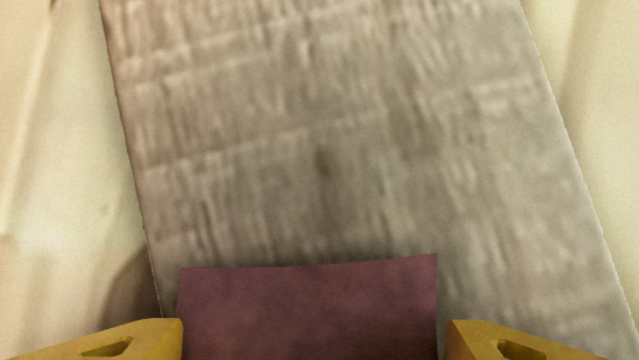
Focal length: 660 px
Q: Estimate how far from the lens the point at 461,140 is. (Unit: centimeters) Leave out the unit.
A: 10.7
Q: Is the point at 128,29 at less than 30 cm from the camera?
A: Yes
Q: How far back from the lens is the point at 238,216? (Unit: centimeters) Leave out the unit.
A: 10.6
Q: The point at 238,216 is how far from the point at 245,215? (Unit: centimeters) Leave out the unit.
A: 0.1
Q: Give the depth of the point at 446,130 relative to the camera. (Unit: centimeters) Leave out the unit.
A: 10.7
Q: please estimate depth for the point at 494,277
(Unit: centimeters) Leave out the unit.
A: 10.2
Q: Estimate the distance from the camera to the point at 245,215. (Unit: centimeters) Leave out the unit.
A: 10.6
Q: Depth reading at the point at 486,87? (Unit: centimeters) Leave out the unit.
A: 10.8
